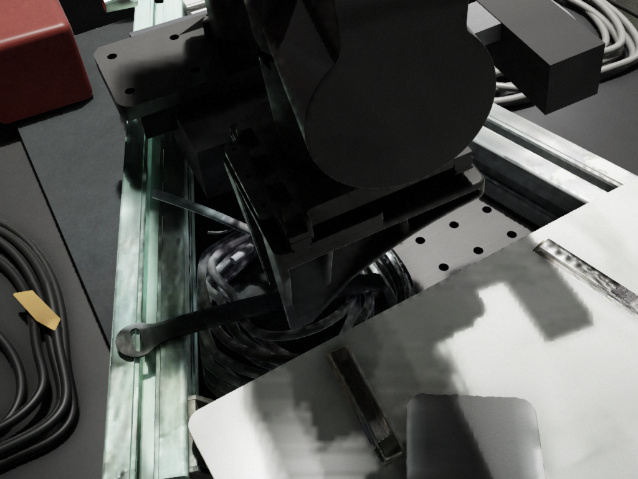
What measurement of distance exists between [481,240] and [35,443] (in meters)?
0.280

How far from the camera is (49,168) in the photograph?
543 mm

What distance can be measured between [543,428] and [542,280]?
8.2 cm

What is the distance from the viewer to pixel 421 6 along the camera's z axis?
0.191 m

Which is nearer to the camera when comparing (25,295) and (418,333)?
(418,333)

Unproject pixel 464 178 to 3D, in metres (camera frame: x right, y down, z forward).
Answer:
(0.065, -0.027, 0.338)

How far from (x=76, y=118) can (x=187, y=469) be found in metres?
0.333

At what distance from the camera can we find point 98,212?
50.9 centimetres

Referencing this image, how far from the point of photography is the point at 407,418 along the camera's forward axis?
30.8 centimetres

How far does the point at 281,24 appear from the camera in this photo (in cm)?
22.8

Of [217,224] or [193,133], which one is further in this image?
[217,224]

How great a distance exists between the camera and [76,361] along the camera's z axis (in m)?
0.442

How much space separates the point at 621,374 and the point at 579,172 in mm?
151

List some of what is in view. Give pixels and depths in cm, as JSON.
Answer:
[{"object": "cable coil", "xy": [38, 305], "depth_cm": 45.4}, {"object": "black strap", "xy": [242, 308], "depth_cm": 39.9}]

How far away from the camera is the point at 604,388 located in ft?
1.133

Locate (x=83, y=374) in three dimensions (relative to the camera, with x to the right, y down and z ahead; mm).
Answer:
(-134, 77, 436)

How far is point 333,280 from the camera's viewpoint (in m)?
0.373

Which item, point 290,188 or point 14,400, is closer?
point 290,188
